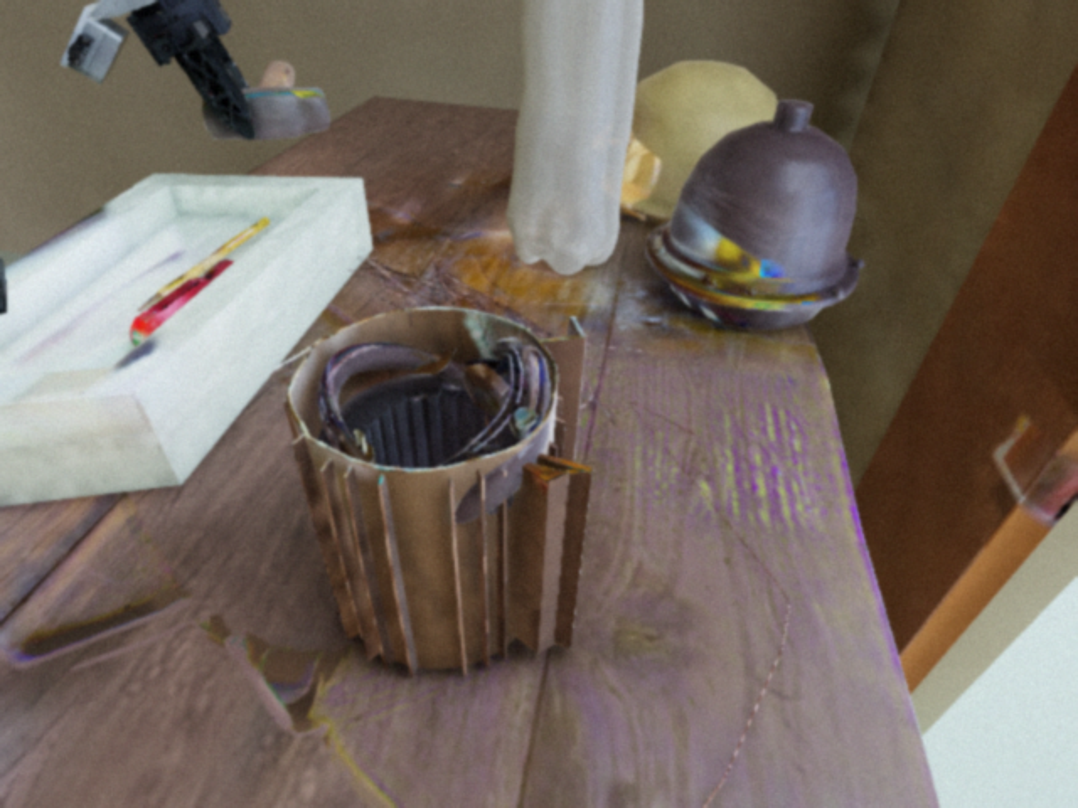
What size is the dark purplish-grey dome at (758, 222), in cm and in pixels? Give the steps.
Real span ≈ 16.7 cm
Edges: (707, 151), (821, 309)
Span in pixels = √((821 − 707)² + (309 − 151)²) = 195 px
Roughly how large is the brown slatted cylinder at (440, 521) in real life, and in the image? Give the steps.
Real span ≈ 17.5 cm
Edges: (432, 306), (446, 667)
Span in pixels = √((446 − 432)² + (667 − 306)²) = 361 px
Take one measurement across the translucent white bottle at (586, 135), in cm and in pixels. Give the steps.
Real span ≈ 10.4 cm
Edges: (515, 130), (629, 139)
Span in pixels = √((629 − 515)² + (139 − 130)²) = 114 px
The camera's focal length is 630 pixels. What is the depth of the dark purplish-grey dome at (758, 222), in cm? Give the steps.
Distance = focal length × real span / span in pixels = 630 × 16.7 / 195 = 54.0 cm
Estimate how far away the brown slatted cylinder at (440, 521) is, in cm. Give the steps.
Distance = focal length × real span / span in pixels = 630 × 17.5 / 361 = 30.5 cm
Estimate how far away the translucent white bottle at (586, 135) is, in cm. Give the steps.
Distance = focal length × real span / span in pixels = 630 × 10.4 / 114 = 57.5 cm
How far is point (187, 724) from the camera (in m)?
0.285
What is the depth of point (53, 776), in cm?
26.7
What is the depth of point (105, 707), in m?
0.290
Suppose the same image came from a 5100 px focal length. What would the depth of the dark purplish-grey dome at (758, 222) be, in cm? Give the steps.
Distance = focal length × real span / span in pixels = 5100 × 16.7 / 195 = 436.8 cm
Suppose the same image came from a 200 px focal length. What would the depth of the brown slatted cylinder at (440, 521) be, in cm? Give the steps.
Distance = focal length × real span / span in pixels = 200 × 17.5 / 361 = 9.7 cm
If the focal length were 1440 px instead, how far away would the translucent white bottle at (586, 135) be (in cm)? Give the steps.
Distance = focal length × real span / span in pixels = 1440 × 10.4 / 114 = 131.4 cm
